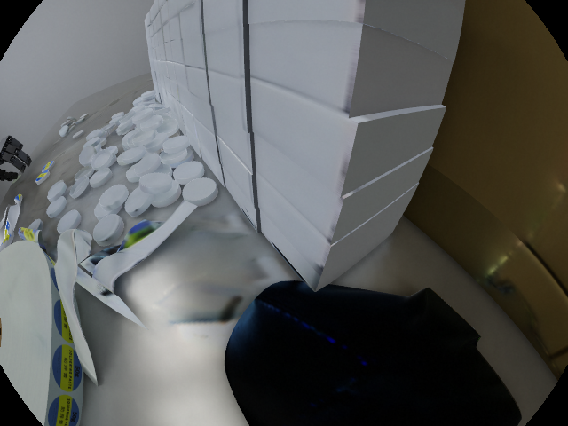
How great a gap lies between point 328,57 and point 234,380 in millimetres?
218

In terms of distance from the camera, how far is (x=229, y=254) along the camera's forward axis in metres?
0.24

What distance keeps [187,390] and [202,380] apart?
1.8 centimetres

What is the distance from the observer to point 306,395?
0.427ft

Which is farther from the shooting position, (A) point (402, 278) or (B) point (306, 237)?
(A) point (402, 278)

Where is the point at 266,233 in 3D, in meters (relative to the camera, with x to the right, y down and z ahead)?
(-0.019, 0.023, 0.246)

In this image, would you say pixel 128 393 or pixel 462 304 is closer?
pixel 128 393

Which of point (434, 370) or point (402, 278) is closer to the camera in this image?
point (434, 370)

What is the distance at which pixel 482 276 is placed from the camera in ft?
0.64

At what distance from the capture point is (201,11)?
0.14m

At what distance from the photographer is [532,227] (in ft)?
0.41

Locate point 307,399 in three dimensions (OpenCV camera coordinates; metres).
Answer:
(0.018, 0.144, 0.128)

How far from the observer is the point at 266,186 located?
0.19m

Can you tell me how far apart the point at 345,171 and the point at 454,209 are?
0.675 ft

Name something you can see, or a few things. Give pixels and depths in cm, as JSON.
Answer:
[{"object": "bare lid", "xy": [67, 219], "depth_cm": 24.3}, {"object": "brown cardboard box", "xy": [493, 256], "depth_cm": 17.7}, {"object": "loose round lid", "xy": [168, 197], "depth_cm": 28.2}]

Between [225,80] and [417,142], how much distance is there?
0.536 feet

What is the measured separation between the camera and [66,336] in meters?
0.12

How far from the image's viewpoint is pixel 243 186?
23.1 centimetres
